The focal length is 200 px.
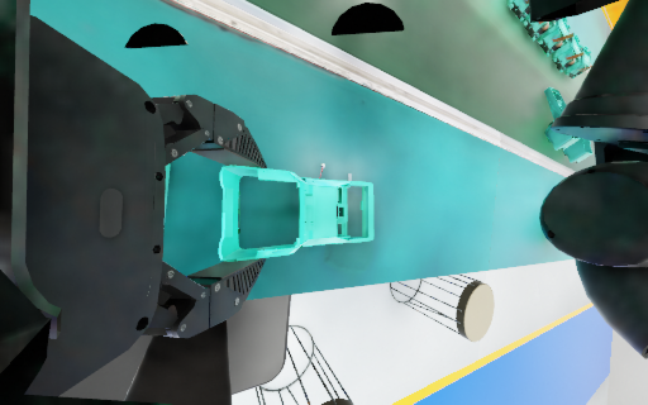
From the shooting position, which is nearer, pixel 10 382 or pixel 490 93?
pixel 10 382

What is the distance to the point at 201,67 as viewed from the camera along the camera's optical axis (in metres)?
0.210

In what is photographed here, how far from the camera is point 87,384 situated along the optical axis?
1.603 ft

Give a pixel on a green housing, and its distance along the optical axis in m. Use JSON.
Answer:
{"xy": [333, 195], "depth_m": 0.238}

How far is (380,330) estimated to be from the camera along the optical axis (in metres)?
1.367

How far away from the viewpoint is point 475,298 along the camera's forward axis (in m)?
1.028

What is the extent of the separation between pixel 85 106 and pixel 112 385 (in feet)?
2.661

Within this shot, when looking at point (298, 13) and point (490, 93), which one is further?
point (490, 93)

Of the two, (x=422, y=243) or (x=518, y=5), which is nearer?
(x=422, y=243)

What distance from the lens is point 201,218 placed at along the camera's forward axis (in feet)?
0.709

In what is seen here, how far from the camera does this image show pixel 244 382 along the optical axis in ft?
2.155

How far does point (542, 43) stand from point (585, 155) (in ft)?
1.263

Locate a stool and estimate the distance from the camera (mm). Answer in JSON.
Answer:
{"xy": [467, 323], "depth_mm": 1003}

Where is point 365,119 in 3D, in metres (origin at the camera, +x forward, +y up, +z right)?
(0.309, 0.125, 0.062)

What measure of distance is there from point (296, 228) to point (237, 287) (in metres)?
0.127

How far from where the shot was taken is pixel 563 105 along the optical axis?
2.110ft

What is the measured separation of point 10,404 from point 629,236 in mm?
239

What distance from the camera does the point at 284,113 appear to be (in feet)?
0.825

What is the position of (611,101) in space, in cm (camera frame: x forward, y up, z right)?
(15.3, 7.5, 21.6)
